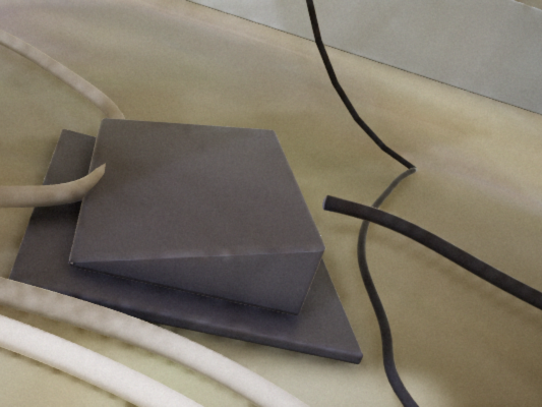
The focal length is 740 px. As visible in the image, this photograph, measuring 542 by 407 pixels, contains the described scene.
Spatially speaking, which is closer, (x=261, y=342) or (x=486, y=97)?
(x=261, y=342)

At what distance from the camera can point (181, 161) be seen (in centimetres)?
26.1

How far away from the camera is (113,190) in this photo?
239 millimetres

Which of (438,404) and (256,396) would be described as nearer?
(256,396)

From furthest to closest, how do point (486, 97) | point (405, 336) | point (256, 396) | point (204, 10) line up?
1. point (486, 97)
2. point (204, 10)
3. point (405, 336)
4. point (256, 396)

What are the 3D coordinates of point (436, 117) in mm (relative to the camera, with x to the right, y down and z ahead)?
(134, -70, 603)

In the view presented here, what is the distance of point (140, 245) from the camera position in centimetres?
21.0

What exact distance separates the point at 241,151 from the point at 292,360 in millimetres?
96

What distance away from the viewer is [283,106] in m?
0.471

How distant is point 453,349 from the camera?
0.806ft

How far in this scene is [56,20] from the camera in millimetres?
482

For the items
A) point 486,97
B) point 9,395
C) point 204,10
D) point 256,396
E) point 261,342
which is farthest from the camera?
point 486,97

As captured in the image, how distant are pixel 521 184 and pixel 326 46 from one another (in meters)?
0.330

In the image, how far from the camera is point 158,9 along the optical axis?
639 mm

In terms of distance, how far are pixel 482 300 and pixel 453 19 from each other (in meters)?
0.531

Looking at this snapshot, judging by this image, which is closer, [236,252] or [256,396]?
[256,396]

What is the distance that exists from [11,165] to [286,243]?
4.39 inches

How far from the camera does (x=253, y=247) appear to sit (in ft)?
0.692

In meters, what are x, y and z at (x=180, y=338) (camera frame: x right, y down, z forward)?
(-0.023, 0.034, 0.186)

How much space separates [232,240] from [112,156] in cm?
7.2

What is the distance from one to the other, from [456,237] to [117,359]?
0.688 ft

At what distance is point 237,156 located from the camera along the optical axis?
0.893ft

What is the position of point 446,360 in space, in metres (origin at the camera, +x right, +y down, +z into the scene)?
(0.056, 0.050, 0.237)
